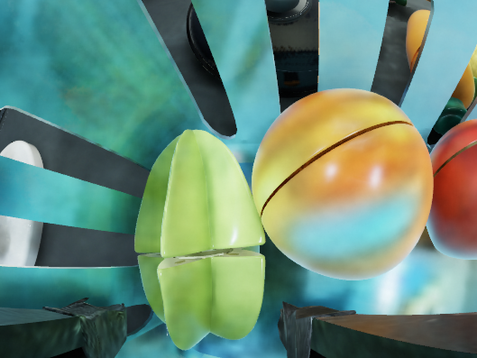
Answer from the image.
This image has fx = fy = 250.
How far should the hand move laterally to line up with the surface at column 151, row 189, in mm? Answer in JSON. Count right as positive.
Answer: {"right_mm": -18}
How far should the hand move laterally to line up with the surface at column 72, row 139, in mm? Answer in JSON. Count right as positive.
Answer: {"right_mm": -105}
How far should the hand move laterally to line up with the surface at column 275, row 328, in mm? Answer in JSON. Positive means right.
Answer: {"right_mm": 30}
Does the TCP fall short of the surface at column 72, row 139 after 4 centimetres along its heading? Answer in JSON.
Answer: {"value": true}
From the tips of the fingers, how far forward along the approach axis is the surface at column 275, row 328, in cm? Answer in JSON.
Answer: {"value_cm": 1.1}
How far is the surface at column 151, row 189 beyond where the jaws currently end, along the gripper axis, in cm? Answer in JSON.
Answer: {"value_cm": 0.6}
